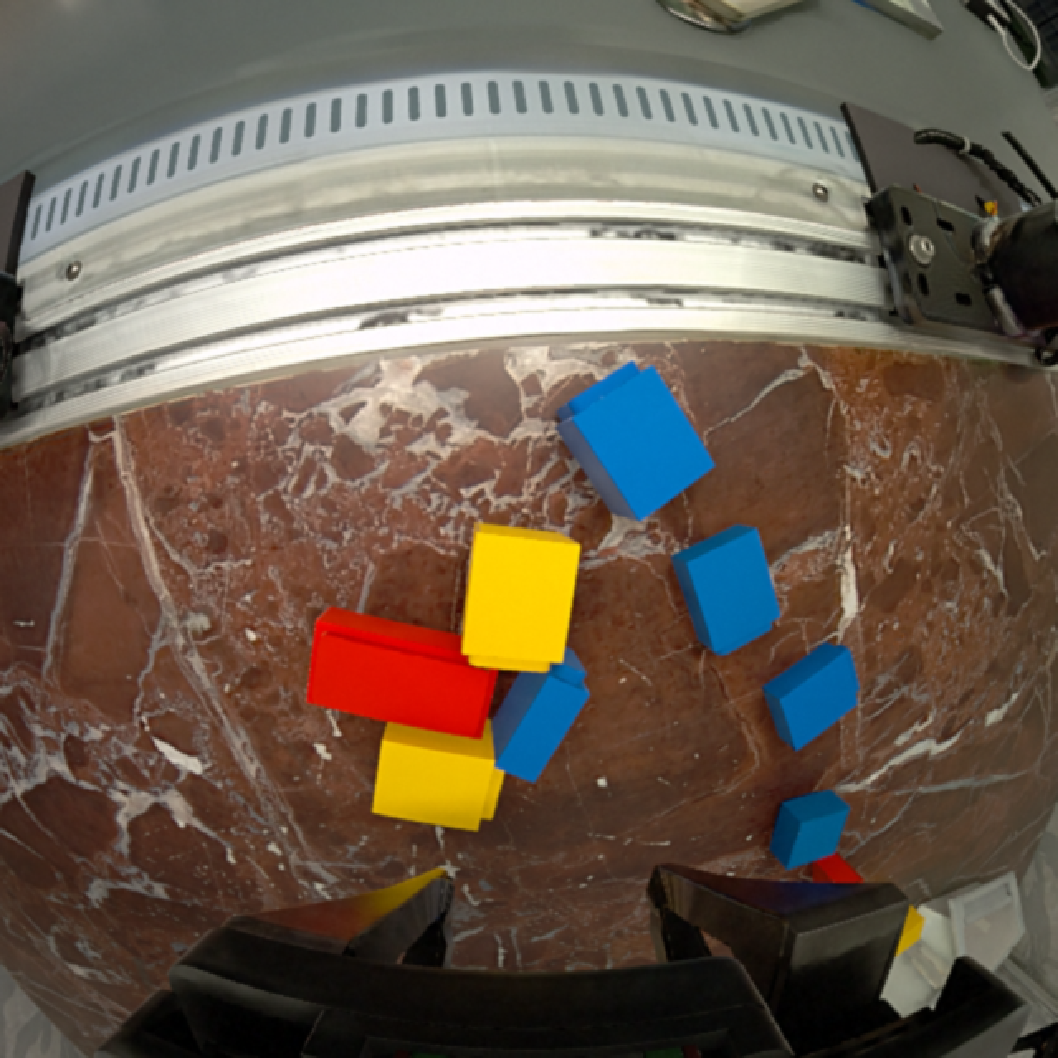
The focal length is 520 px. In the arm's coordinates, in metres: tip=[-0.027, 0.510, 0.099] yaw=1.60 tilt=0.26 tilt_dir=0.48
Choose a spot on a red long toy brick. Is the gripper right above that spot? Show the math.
Red long toy brick: pixel (387, 683)
Going straight down, the gripper lands at: (519, 745)
Offset right in the image ≈ -0.046 m
Offset up in the image ≈ 0.038 m
Image right, in the arm's axes = (cos(yaw), sin(yaw)) = (cos(1.60), sin(1.60)) = (-0.029, 1.000)
Image up, in the arm's axes = (-sin(yaw), cos(yaw)) = (-1.000, -0.029)
Move = offset right × image right + offset up × image up = -0.046 × (-0.029, 1.000) + 0.038 × (-1.000, -0.029) = (-0.037, -0.047) m
Target = tip + move = (-0.027, 0.510) + (-0.037, -0.047) = (-0.064, 0.463) m
Length of the move = √((-0.037)² + (-0.047)²) = 0.060 m
Lined up (within 0.02 m)? 0.060 ≥ 0.02, so no
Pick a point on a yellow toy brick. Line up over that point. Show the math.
Yellow toy brick: pixel (405, 777)
Going straight down, the gripper lands at: (519, 745)
Offset right in the image ≈ -0.042 m
Offset up in the image ≈ 0.006 m (as if seen from straight overhead; perspective puts the point's pixel below the landing spot)
Image right, in the arm's axes = (cos(yaw), sin(yaw)) = (cos(1.60), sin(1.60)) = (-0.029, 1.000)
Image up, in the arm's axes = (-sin(yaw), cos(yaw)) = (-1.000, -0.029)
Move = offset right × image right + offset up × image up = -0.042 × (-0.029, 1.000) + 0.006 × (-1.000, -0.029) = (-0.005, -0.042) m
Target = tip + move = (-0.027, 0.510) + (-0.005, -0.042) = (-0.032, 0.468) m
Length of the move = √((-0.005)² + (-0.042)²) = 0.042 m
Lined up to begin with (within 0.02 m)? 0.042 ≥ 0.02, so no
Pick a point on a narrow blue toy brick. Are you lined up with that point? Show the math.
Narrow blue toy brick: pixel (514, 729)
Going straight down, the gripper lands at: (519, 745)
Offset right in the image ≈ -0.004 m
Offset up in the image ≈ 0.023 m
Image right, in the arm's axes = (cos(yaw), sin(yaw)) = (cos(1.60), sin(1.60)) = (-0.029, 1.000)
Image up, in the arm's axes = (-sin(yaw), cos(yaw)) = (-1.000, -0.029)
Move = offset right × image right + offset up × image up = -0.004 × (-0.029, 1.000) + 0.023 × (-1.000, -0.029) = (-0.023, -0.005) m
Target = tip + move = (-0.027, 0.510) + (-0.023, -0.005) = (-0.050, 0.505) m
Length of the move = √((-0.023)² + (-0.005)²) = 0.024 m
Lined up (within 0.02 m)? 0.024 ≥ 0.02, so no
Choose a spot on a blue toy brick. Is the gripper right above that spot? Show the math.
Blue toy brick: pixel (746, 602)
Going straight down, the gripper lands at: (519, 745)
Offset right in the image ≈ 0.085 m
Offset up in the image ≈ 0.059 m
Image right, in the arm's axes = (cos(yaw), sin(yaw)) = (cos(1.60), sin(1.60)) = (-0.029, 1.000)
Image up, in the arm's axes = (-sin(yaw), cos(yaw)) = (-1.000, -0.029)
Move = offset right × image right + offset up × image up = 0.085 × (-0.029, 1.000) + 0.059 × (-1.000, -0.029) = (-0.061, 0.083) m
Target = tip + move = (-0.027, 0.510) + (-0.061, 0.083) = (-0.088, 0.593) m
Length of the move = √((-0.061)² + 0.083²) = 0.103 m
Lined up (within 0.02 m)? 0.103 ≥ 0.02, so no
